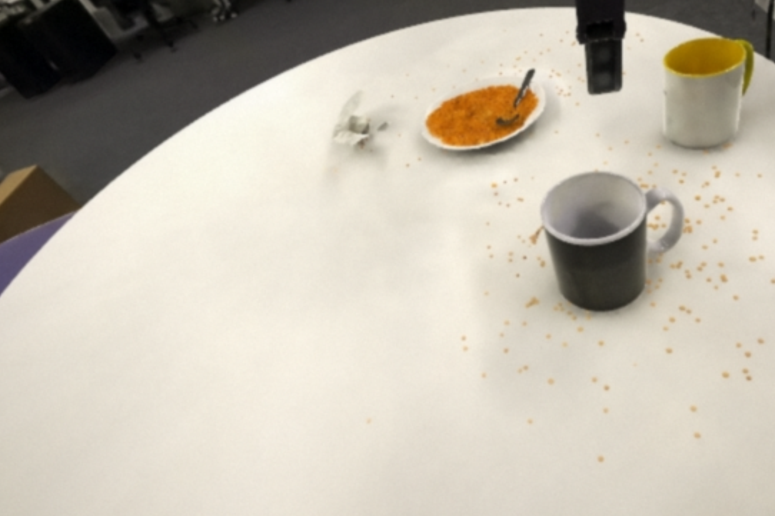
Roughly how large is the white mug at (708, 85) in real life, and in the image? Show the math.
Physical size: about 12.5 cm
Edges: (708, 37), (708, 148)
Size in pixels = 148 - 37 = 111 px
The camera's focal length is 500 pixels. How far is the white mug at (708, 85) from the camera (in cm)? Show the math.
Distance = focal length * physical size / size in pixels = 500 * 12.5 / 111 = 56.3 cm
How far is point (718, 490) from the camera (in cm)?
34.3
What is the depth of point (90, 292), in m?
0.719
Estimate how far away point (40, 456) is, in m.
0.529
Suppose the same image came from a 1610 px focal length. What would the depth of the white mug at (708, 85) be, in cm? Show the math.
Distance = focal length * physical size / size in pixels = 1610 * 12.5 / 111 = 181.3 cm
